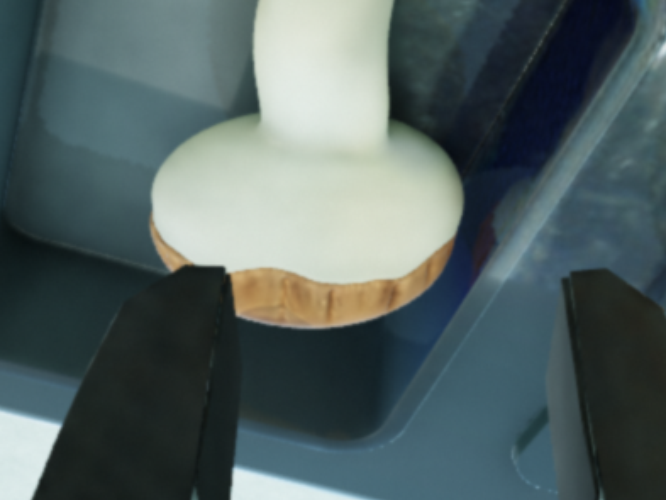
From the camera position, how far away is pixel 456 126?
0.720 feet

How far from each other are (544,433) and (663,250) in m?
0.055

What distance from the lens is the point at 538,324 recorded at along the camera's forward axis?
0.701 ft

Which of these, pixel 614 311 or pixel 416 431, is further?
pixel 416 431

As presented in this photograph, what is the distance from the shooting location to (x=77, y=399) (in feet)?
0.401

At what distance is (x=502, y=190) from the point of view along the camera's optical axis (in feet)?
0.668

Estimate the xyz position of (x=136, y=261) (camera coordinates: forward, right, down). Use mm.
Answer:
(258, -45, 3)

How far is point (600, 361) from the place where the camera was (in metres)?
0.122

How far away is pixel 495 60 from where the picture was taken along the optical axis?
0.207 metres

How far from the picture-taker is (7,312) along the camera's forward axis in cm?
24.1

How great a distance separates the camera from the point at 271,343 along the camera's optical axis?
256 mm

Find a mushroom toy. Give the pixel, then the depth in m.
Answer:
(371, 224), 0.192 m

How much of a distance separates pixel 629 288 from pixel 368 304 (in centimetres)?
7.6

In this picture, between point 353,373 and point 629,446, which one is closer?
point 629,446

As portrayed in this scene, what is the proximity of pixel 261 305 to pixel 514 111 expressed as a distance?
0.061 m

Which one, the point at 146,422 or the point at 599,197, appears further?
the point at 599,197

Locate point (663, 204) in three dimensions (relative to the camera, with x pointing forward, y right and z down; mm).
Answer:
(189, 57, -8)

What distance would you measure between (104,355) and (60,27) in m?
0.104
